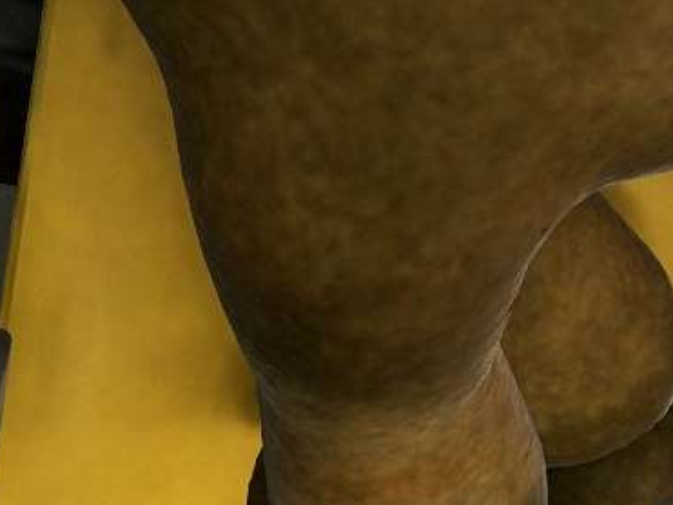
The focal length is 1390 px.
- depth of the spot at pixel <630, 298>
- ~149 millimeters
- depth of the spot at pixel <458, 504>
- ~133 millimeters
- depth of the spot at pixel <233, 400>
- ~188 millimeters
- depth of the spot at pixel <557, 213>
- ~102 millimeters
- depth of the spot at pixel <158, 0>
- ~95 millimeters
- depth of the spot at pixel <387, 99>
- ~90 millimeters
